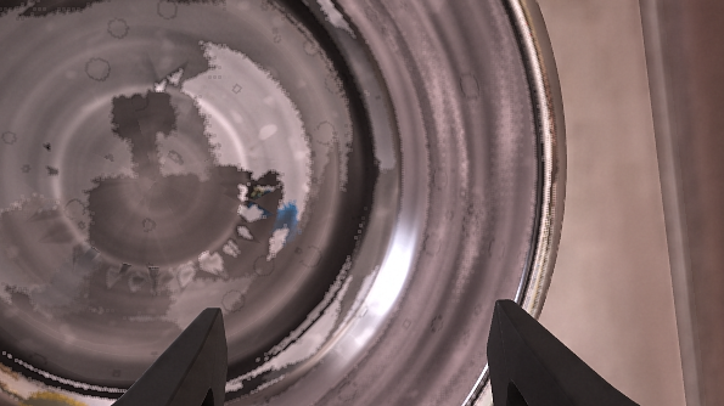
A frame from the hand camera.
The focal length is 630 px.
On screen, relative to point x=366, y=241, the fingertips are lower.
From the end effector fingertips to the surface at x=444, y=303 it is 0.075m.
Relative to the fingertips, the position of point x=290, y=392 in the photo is lower.
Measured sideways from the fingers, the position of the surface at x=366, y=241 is 0.006m to the right.
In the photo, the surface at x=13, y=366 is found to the left of the gripper.
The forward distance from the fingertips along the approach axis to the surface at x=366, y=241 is 0.080m.
